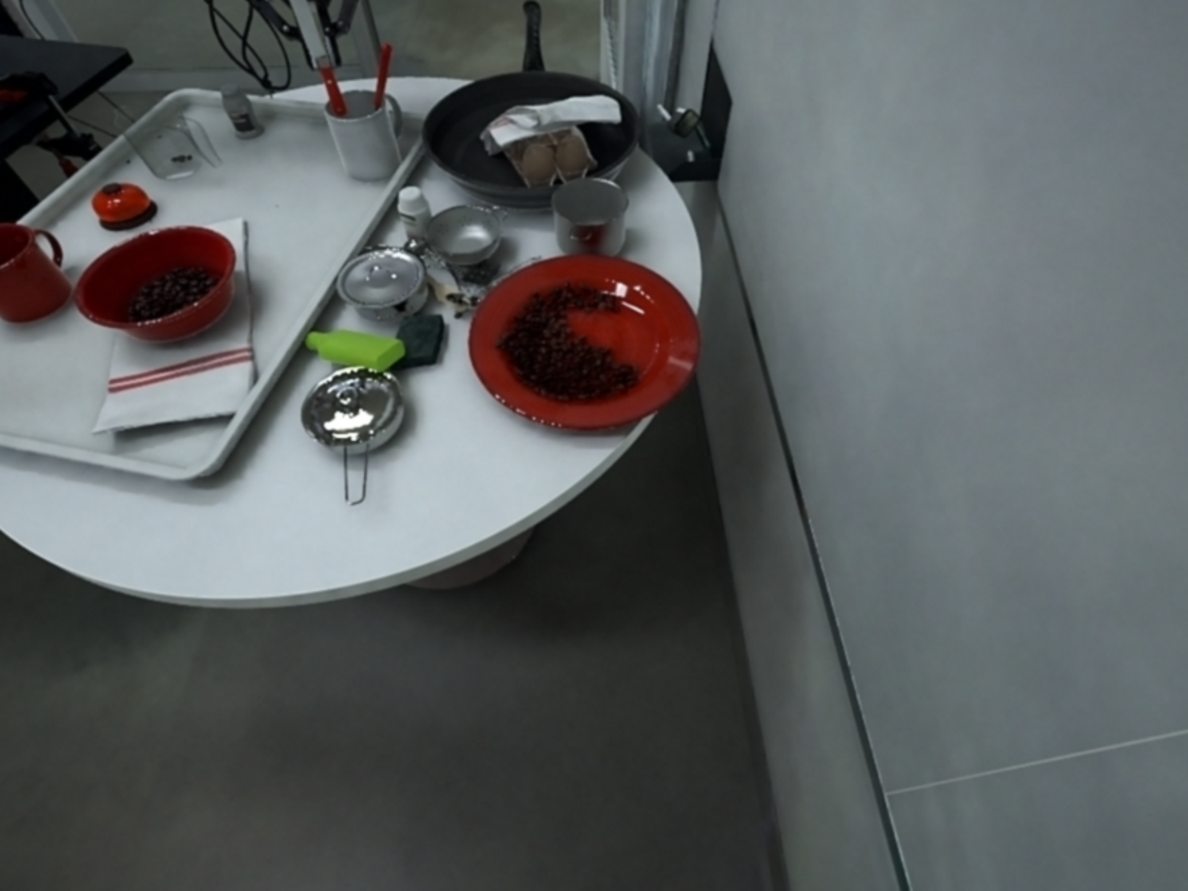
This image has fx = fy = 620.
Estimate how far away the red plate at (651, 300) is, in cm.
68.4
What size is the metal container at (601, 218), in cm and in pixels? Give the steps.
True size ≈ 8.8 cm
Edge pixels: (553, 215), (626, 217)
Apparent size = sqrt((626 - 553)^2 + (217 - 215)^2) = 73 px
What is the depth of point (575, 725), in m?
1.12
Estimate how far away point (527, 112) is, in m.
0.87
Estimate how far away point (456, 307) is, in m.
0.74
